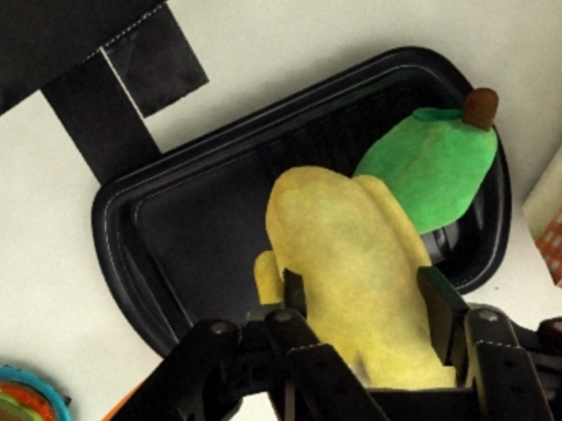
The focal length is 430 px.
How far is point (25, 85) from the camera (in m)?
1.038
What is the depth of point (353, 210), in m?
0.155
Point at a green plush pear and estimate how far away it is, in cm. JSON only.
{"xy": [451, 174], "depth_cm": 19.7}
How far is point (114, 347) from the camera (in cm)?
33.3
